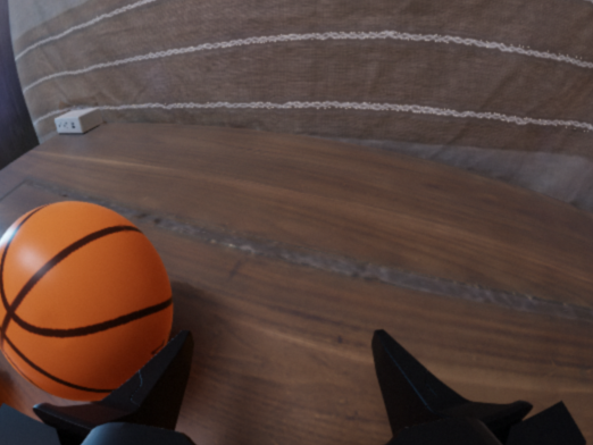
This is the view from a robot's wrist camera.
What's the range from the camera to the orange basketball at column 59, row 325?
8.4 centimetres
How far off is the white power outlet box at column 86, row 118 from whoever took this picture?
52.9 centimetres
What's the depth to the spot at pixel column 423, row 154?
42.4 centimetres
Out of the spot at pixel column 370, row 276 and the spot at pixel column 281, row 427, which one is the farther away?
the spot at pixel column 370, row 276
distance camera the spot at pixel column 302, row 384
16.0 centimetres
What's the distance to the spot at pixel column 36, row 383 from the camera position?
8.1 centimetres
